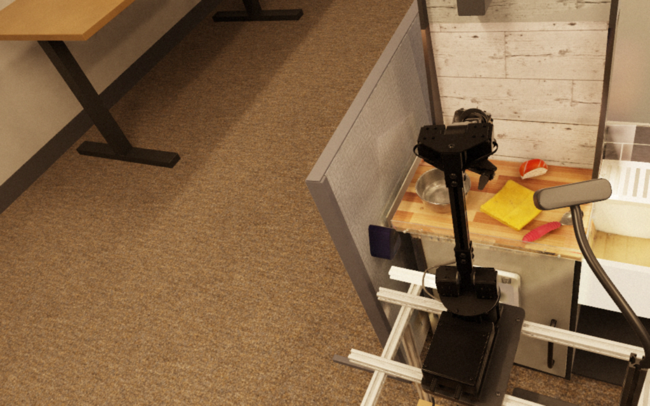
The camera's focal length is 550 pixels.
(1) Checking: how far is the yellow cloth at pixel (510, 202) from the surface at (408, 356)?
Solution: 0.390 metres.
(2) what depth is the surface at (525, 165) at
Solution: 1.197 metres.
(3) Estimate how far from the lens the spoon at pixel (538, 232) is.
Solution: 1.088 metres.
